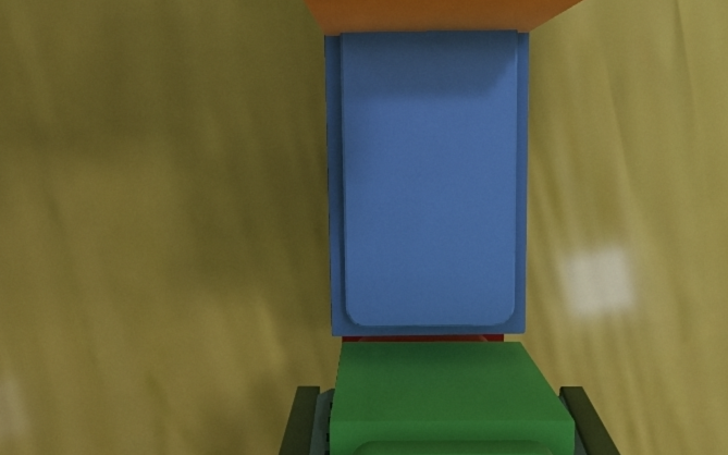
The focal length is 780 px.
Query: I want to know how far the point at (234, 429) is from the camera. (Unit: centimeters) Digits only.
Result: 23.3
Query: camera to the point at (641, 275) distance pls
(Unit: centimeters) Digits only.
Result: 22.5
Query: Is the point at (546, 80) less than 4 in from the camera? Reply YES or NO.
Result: NO
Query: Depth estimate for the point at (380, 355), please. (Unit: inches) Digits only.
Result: 5.2
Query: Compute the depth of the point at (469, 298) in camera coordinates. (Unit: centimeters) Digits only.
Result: 12.3
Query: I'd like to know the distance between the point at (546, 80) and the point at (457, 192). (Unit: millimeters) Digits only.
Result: 110
